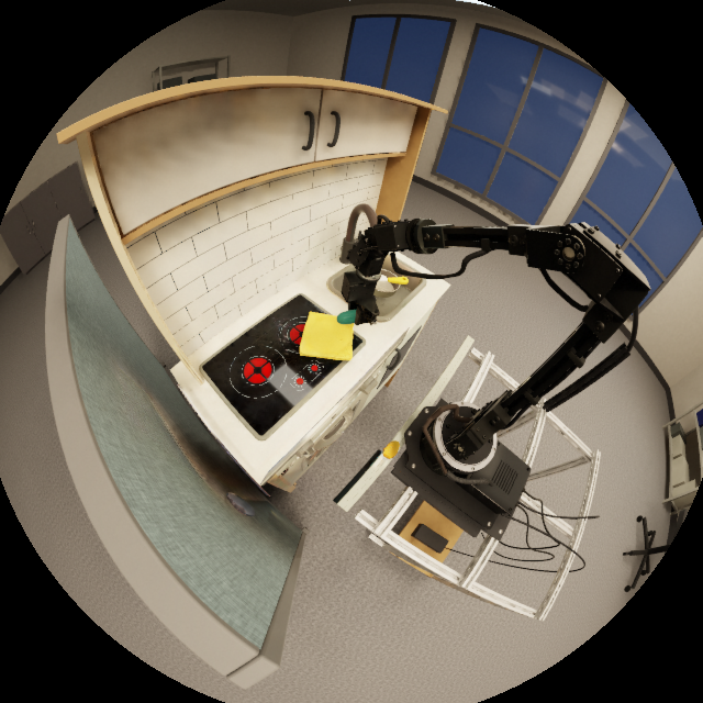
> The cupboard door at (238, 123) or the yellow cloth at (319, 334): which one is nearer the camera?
cupboard door
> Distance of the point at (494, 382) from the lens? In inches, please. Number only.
50.9
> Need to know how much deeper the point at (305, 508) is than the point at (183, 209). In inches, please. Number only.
24.5
